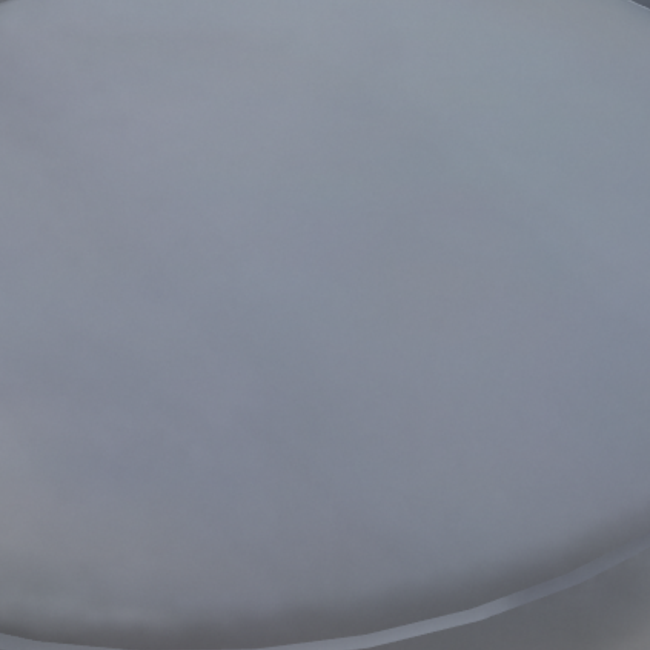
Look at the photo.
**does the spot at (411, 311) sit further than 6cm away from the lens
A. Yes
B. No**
B.

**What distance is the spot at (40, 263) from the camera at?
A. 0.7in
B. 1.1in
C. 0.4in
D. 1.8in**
B.

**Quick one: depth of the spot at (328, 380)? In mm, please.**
24mm

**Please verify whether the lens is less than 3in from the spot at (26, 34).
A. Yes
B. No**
A.

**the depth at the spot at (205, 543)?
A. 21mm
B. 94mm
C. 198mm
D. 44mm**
A.

